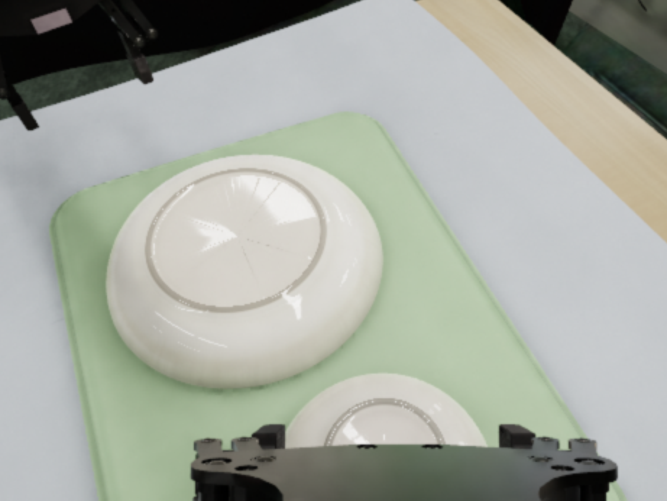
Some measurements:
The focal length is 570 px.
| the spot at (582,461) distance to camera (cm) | 12 |
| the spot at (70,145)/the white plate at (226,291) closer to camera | white plate at (226,291) |
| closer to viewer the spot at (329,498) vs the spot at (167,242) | spot at (329,498) |
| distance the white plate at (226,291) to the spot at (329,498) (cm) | 25 |
